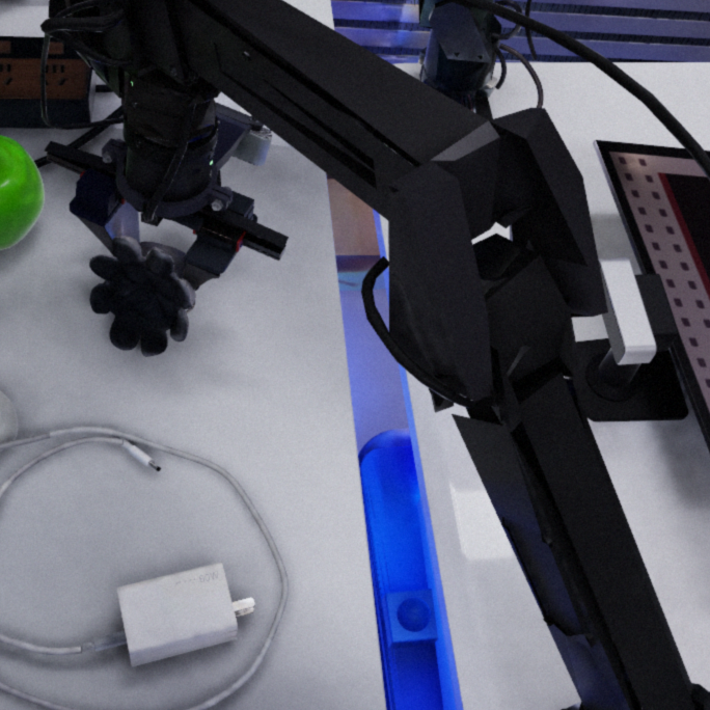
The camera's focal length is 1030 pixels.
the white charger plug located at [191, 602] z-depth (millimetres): 638
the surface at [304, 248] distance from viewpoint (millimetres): 828
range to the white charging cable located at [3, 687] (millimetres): 626
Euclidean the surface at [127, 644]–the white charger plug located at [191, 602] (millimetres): 54
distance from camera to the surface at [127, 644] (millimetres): 653
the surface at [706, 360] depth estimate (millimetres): 730
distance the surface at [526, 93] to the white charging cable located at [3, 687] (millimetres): 658
